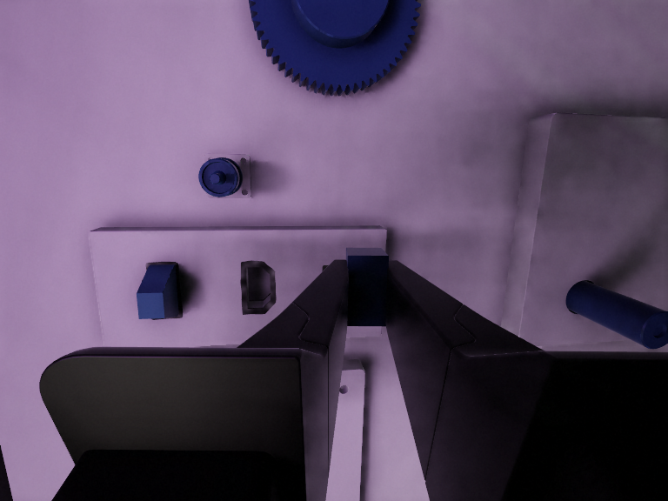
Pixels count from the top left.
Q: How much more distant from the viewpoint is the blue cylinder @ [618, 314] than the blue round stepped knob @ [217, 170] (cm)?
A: about 2.4 cm
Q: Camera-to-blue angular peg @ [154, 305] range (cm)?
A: about 12.6 cm
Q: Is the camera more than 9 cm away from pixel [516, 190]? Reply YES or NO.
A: YES
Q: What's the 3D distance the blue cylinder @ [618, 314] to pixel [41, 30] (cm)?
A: about 23.9 cm
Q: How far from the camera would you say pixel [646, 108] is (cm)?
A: about 16.6 cm
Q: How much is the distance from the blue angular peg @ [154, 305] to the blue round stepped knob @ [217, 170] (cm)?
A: about 5.3 cm
